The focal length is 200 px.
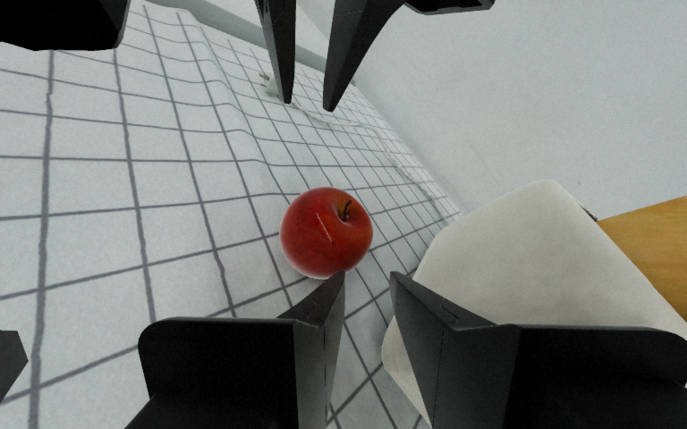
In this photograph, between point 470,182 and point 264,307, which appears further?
point 470,182

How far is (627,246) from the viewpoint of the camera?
12.9cm

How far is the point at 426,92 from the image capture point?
0.502 meters

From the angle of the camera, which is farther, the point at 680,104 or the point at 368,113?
the point at 368,113

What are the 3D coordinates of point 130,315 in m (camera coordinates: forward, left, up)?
(0.116, 0.124, -0.059)

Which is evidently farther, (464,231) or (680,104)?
(680,104)

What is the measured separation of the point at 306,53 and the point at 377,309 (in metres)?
0.599

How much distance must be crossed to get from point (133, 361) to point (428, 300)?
154 mm

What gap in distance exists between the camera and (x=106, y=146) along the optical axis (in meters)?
0.161

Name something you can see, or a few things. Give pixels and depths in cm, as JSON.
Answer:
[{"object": "red apple", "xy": [318, 214], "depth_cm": 14.0}]

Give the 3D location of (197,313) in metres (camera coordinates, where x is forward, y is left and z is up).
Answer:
(0.131, 0.096, -0.065)

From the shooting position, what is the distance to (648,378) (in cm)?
3.4

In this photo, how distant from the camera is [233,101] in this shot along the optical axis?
0.268m

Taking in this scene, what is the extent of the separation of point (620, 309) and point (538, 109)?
0.452 meters

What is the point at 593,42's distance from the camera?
1.028 ft

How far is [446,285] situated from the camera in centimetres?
15.1

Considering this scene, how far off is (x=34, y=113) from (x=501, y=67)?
0.633 m

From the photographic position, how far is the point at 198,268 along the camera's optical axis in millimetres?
145
